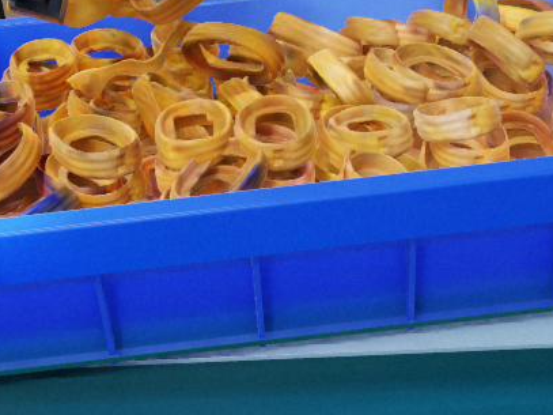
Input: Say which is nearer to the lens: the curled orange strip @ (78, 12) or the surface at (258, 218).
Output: the surface at (258, 218)
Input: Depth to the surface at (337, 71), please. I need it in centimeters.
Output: ~86.6 centimeters
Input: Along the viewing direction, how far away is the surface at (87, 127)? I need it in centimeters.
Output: ~80.5 centimeters
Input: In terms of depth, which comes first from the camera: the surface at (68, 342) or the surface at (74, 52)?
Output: the surface at (68, 342)
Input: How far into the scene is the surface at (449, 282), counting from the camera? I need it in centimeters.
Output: ~69.0 centimeters
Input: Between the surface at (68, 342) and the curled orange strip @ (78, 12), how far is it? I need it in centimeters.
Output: ~27.0 centimeters
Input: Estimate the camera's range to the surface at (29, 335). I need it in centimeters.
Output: ~67.2 centimeters
